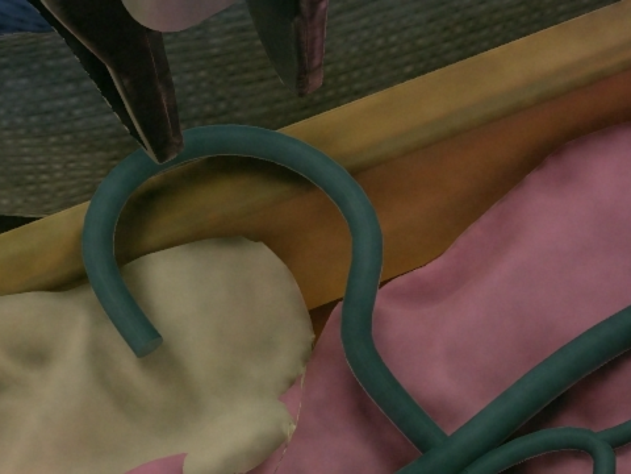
| point-to-point distance the teal plastic clothes hanger located at <544, 382>–the surface at <276, 270> | 0.062 m |
| true distance the surface at <51, 433> to the surface at <406, 36> | 0.136 m |
| distance camera to the teal plastic clothes hanger located at <544, 382> | 0.583 m |
| the surface at <242, 317> depth value | 0.602 m |
| distance from the surface at <487, 240> to the surface at <242, 317> | 0.058 m |
| the surface at <406, 36> camera range | 0.656 m |
| the surface at <508, 344> range from camera | 0.602 m |
| the surface at <487, 240> distance from viewpoint | 0.628 m |
